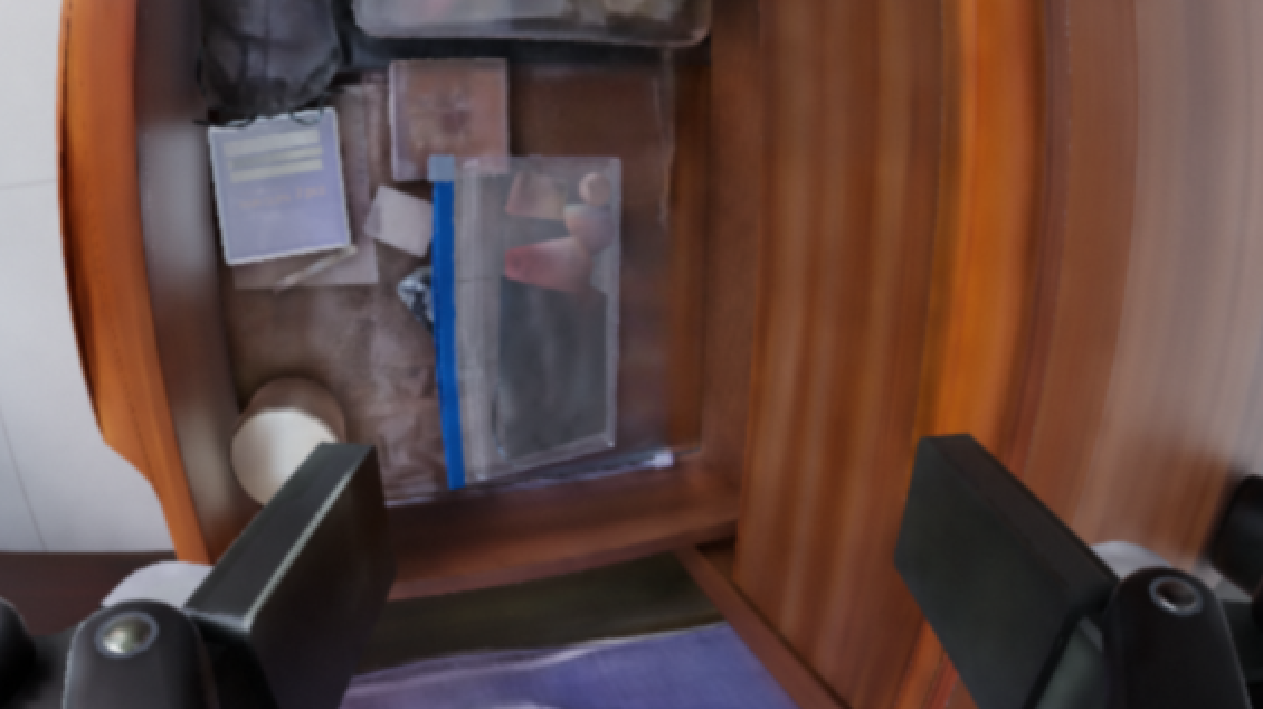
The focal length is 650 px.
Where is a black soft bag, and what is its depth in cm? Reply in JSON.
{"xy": [291, 32], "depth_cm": 29.1}
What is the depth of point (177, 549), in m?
0.239
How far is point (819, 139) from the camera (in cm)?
25.8
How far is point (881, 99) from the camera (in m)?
0.220
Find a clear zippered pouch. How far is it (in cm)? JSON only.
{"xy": [492, 285], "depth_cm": 36.2}
